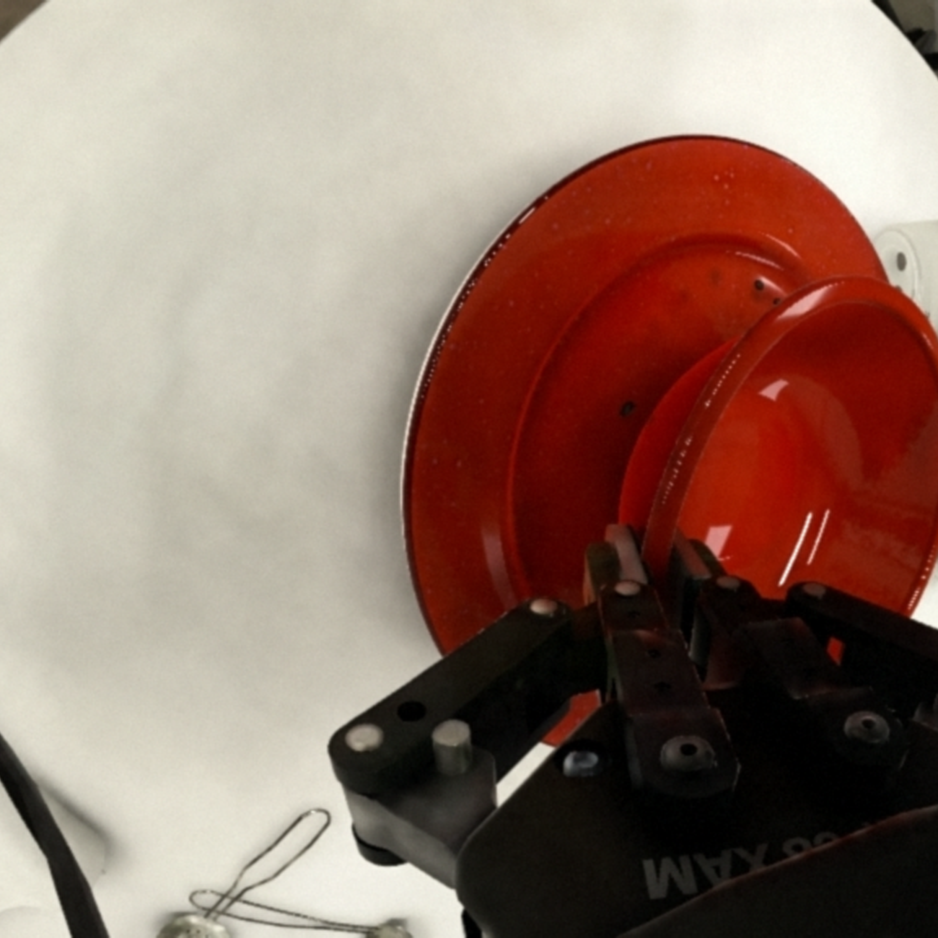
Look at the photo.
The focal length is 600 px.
### Quick one: lateral offset from the jaws to the small steel ladle at (399, 932)? A rough figure will do. Don't use digits.
ten centimetres left

### Would the jaws have to travel up or down in the wrist-cam image to be aimed directly at the small steel ladle at (399, 932)?
down

### How much more must the gripper move forward for its fingers to be level with the small steel ladle at (399, 932)? A rough figure will do. Don't use digits.
two centimetres

